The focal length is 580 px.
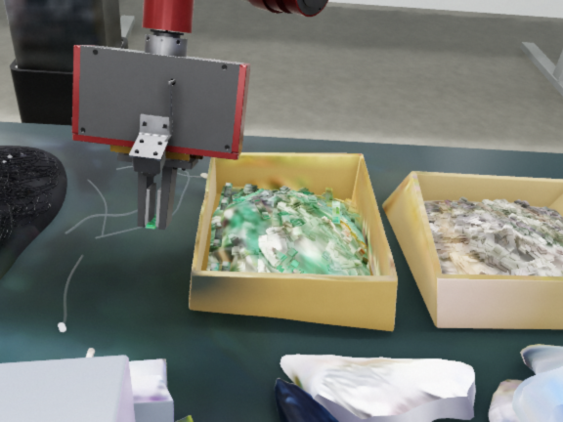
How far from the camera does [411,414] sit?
19.17 inches

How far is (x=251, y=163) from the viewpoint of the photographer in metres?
0.719

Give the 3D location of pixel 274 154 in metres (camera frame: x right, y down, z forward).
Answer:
(-0.009, -0.069, 0.717)

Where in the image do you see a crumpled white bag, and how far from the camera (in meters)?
[339,391], 0.498 meters

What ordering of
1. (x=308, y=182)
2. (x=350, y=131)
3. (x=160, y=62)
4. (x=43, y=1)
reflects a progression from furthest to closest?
(x=350, y=131)
(x=43, y=1)
(x=308, y=182)
(x=160, y=62)

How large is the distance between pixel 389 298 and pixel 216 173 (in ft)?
0.921

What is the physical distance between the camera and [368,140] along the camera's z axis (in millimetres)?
2363

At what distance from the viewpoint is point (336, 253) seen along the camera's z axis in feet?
2.033

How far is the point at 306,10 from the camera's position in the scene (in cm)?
71.6

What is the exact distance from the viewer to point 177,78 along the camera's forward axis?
0.498 meters

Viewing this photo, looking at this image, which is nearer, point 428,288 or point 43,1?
point 428,288

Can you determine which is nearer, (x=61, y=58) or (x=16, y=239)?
(x=16, y=239)

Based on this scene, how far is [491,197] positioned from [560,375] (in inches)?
15.46

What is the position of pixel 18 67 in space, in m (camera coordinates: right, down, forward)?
(-0.424, -0.231, 0.926)

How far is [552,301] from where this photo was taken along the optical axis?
0.592 m

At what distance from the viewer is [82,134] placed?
513 mm

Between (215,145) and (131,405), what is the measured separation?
25.1 centimetres

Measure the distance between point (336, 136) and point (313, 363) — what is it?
1.896 metres
